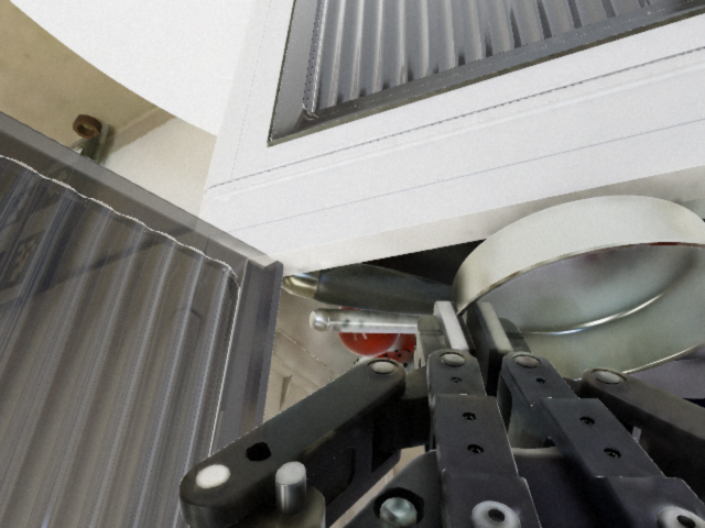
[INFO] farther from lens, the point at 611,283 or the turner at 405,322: turner at 405,322
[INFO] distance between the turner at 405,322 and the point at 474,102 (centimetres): 10.5
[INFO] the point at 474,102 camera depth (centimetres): 18.9
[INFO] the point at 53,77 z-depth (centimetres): 141.3
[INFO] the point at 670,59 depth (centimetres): 16.2
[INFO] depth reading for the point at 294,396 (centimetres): 28.2
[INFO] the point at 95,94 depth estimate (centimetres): 145.7
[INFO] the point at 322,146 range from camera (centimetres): 21.3
